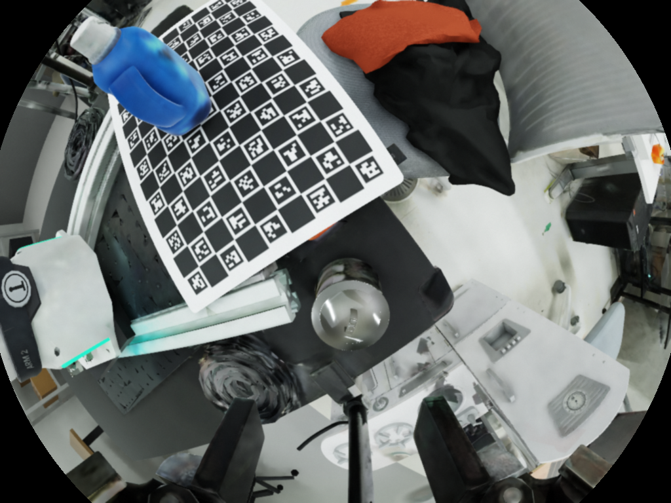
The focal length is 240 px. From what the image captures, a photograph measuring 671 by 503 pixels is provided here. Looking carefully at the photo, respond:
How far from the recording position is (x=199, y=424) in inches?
11.07

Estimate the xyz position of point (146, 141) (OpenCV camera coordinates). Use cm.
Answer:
(-17.7, -10.3, 16.1)

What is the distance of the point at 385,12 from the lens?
0.291 meters

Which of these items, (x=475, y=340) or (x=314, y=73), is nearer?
(x=314, y=73)

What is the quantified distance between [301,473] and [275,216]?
78.59 inches

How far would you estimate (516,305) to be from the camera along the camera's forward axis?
0.591 metres

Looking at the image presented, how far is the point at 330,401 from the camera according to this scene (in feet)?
3.677

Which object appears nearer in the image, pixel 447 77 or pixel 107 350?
pixel 107 350

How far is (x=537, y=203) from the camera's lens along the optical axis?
0.935 metres

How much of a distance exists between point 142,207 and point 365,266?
0.214 meters

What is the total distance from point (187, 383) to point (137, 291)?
149 millimetres

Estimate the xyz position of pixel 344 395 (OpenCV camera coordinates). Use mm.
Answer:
(10, 155, 228)

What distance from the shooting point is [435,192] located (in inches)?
37.80

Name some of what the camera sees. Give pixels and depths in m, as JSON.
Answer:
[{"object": "blue bottle", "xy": [142, 67], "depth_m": 0.077}, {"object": "red cloth", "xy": [375, 42], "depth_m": 0.305}]

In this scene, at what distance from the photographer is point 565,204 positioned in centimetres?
92.2

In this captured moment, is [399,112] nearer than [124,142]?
No

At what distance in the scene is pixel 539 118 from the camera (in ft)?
0.855

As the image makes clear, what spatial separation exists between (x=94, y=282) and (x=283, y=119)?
0.253 metres
